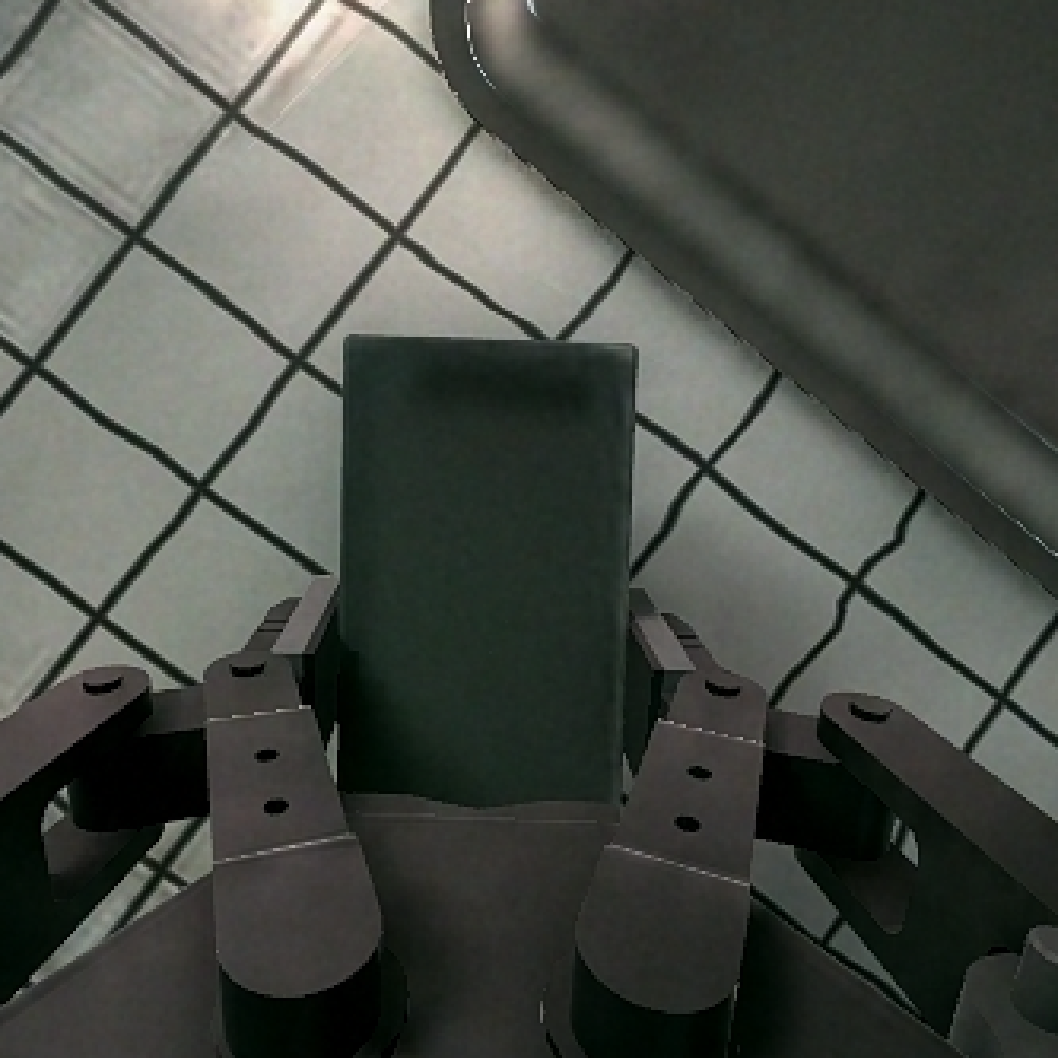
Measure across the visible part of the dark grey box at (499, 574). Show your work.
Actual size ≈ 4.9 cm
Opposite edges: (340, 568), (628, 579)
Size in pixels = √((628 - 340)² + (579 - 568)²) = 288 px
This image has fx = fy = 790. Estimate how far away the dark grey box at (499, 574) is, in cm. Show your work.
Depth = focal length × actual size / size in pixels = 790 × 4.9 / 288 = 13.4 cm
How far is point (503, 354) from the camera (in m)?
0.133
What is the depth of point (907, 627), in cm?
19.7
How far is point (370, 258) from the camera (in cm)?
18.8
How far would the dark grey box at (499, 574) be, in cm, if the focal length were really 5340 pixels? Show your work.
Depth = focal length × actual size / size in pixels = 5340 × 4.9 / 288 = 90.9 cm
